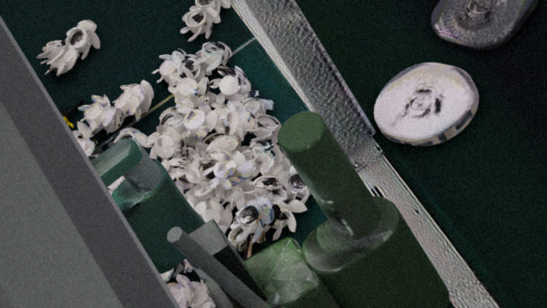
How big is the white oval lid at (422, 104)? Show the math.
Real size ~ 12.3 cm
Endpoints: (374, 104), (477, 104)
Apparent size = 477 - 374 = 103 px
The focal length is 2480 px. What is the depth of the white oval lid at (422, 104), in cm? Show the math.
Distance = focal length * real size / apparent size = 2480 * 12.3 / 103 = 296.2 cm
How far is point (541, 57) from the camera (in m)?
2.77
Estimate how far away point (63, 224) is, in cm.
111.4
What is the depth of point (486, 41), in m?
2.80
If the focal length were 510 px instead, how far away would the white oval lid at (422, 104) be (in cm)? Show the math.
Distance = focal length * real size / apparent size = 510 * 12.3 / 103 = 60.9 cm
